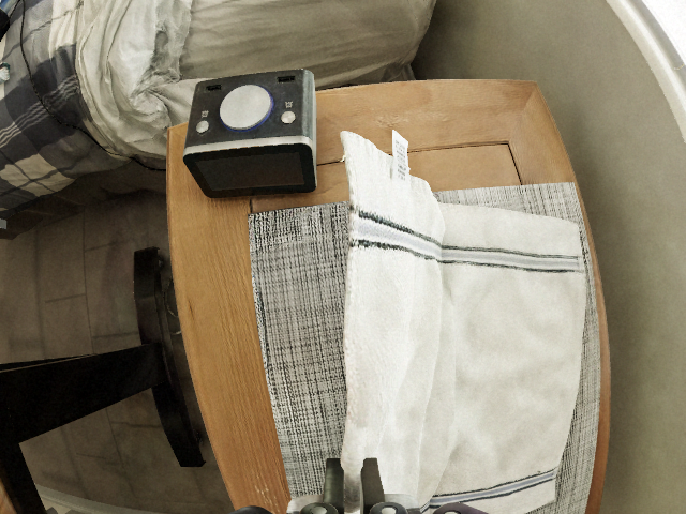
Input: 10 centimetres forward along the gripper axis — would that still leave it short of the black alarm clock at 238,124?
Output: nope
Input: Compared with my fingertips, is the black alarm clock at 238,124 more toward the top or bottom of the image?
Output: The black alarm clock at 238,124 is closer to the top edge than the fingertips.
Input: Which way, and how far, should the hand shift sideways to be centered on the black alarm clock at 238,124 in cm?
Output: Roughly 7.7 centimetres left.
